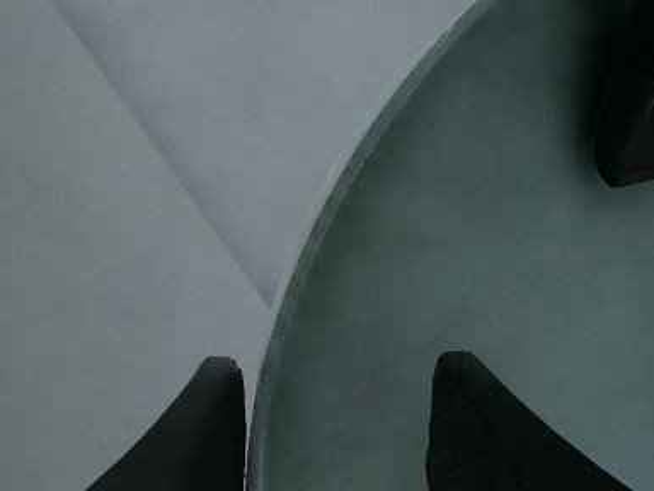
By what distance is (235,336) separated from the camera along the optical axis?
466mm

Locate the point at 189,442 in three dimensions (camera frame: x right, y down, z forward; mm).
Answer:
(-16, 23, 87)

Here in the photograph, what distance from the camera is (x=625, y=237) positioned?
15.6cm

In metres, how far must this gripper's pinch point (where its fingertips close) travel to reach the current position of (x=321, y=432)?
0.020

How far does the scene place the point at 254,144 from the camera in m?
0.518

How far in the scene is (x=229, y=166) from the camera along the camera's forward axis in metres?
0.526

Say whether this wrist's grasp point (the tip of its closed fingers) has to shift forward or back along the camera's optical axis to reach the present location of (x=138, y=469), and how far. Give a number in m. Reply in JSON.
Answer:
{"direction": "back", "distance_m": 0.037}

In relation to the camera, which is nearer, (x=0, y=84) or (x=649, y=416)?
(x=649, y=416)

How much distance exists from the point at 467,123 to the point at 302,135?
38.0cm

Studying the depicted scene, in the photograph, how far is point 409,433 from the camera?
0.147 m

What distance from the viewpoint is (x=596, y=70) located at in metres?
0.140

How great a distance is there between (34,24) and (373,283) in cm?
46.6

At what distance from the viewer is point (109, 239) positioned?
0.427m

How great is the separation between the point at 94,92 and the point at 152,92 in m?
0.041

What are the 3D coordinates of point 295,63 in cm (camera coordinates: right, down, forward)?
(-2.1, -12.0, 50.1)

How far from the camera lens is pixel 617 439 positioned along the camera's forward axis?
6.90 inches

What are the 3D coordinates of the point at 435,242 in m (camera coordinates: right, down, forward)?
(0.019, 0.000, 0.135)

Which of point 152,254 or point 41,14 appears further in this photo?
point 41,14

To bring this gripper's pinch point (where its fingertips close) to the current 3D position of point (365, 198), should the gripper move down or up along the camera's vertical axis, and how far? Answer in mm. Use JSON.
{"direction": "up", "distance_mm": 35}

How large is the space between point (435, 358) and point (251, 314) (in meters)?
0.362

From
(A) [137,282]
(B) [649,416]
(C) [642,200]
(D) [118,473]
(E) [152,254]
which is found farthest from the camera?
(E) [152,254]

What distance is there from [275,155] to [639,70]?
1.319ft

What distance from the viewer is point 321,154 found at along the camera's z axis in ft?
1.644

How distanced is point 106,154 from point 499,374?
384 mm

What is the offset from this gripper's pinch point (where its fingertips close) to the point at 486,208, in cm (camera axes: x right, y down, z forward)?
(2.8, -3.4, 2.0)

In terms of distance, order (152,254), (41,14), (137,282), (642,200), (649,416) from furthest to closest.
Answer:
1. (41,14)
2. (152,254)
3. (137,282)
4. (649,416)
5. (642,200)

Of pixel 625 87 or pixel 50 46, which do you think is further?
pixel 50 46
